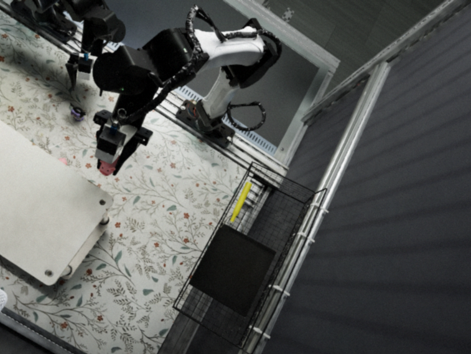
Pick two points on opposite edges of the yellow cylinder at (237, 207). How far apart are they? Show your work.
True size ≈ 11.3 cm
Edge pixels: (230, 223), (250, 181)
Size in pixels = √((250 - 230)² + (223 - 181)²) = 47 px
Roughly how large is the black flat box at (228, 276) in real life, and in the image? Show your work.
True size ≈ 15.7 cm
Edge pixels: (216, 300), (250, 237)
Size in pixels = √((250 - 216)² + (300 - 237)²) = 72 px
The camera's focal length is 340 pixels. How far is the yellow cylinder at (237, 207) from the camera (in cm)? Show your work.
Distance = focal length · true size / size in pixels = 340 · 11.3 / 47 = 81.7 cm
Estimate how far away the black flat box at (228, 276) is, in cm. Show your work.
Distance = focal length · true size / size in pixels = 340 · 15.7 / 72 = 74.1 cm
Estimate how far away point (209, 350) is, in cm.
86.7
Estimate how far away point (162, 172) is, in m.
1.073
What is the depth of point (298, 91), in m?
1.274
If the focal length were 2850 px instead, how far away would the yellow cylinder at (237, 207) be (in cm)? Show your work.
Distance = focal length · true size / size in pixels = 2850 · 11.3 / 47 = 685.2 cm
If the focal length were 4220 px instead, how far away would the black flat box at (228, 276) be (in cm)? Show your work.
Distance = focal length · true size / size in pixels = 4220 · 15.7 / 72 = 920.2 cm
